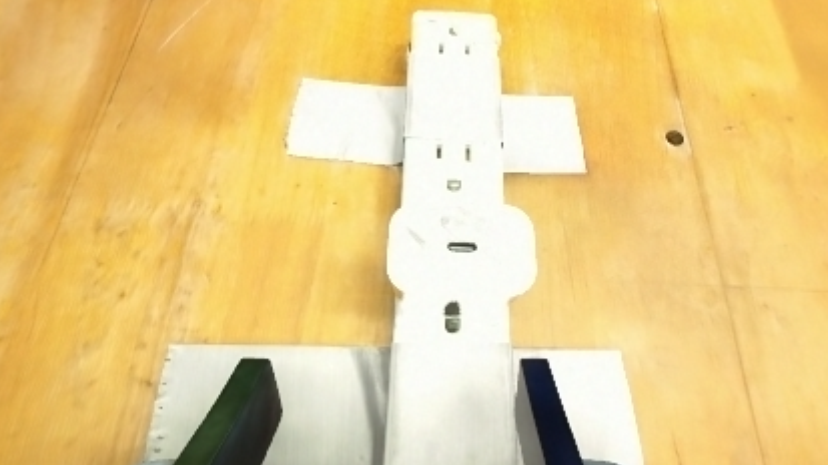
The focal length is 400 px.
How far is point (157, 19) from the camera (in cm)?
23.0
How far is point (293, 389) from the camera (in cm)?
16.0
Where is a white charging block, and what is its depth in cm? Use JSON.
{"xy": [464, 279], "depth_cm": 11.0}
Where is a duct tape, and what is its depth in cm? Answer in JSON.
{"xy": [365, 115], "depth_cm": 21.0}
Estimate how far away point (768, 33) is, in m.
0.247
